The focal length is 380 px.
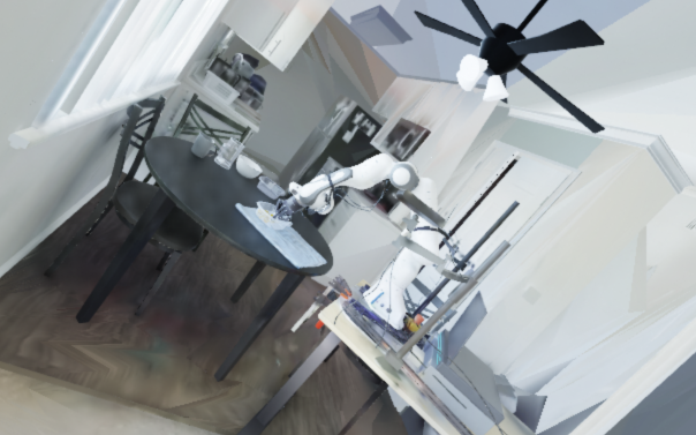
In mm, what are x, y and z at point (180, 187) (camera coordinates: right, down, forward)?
(-669, -120, 1515)

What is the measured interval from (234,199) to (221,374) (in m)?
0.853

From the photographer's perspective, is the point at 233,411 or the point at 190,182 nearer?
the point at 190,182

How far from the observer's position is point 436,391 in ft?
4.595

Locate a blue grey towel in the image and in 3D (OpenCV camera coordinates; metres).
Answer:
[300, 249], at (-0.229, 0.155, 1.811)

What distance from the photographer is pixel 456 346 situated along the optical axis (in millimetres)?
1437

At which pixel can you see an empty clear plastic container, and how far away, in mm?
(264, 186), 2203 mm

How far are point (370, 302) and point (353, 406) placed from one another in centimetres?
117.1

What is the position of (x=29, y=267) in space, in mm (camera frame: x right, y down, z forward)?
(-1397, 218, 1679)

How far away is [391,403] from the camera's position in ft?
9.080

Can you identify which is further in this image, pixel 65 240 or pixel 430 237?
pixel 65 240

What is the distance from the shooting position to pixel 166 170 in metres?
1.566

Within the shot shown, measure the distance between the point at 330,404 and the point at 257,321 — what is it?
873 millimetres

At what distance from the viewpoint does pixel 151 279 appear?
84.24 inches

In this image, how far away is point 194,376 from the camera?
70.10 inches

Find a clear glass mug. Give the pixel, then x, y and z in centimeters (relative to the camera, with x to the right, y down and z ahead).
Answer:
[231, 150], at (-64.7, -37.0, 209.0)

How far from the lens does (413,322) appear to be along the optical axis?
1.770 metres

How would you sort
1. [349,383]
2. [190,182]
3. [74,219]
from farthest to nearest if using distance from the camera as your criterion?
1. [349,383]
2. [74,219]
3. [190,182]

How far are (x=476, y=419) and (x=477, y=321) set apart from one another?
35.2cm

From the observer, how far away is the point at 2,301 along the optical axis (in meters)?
1.473

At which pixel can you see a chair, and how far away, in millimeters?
(129, 193), 1809 millimeters
